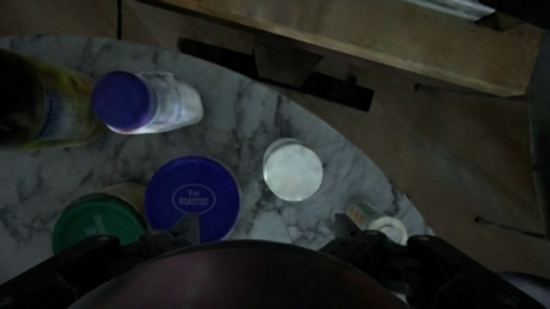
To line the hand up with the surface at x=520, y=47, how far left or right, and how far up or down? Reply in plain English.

Move 30.1 centimeters to the right and 15.7 centimeters up.

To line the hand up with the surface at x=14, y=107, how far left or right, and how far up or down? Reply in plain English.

Move 17.0 centimeters to the left and 7.1 centimeters up.

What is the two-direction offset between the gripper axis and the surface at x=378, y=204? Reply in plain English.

The sideways and vertical offset from the gripper's axis to the surface at x=378, y=204 is 12.4 centimeters to the right and 2.8 centimeters down.

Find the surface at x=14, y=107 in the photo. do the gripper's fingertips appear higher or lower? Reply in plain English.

The gripper's fingertips are lower in the photo.

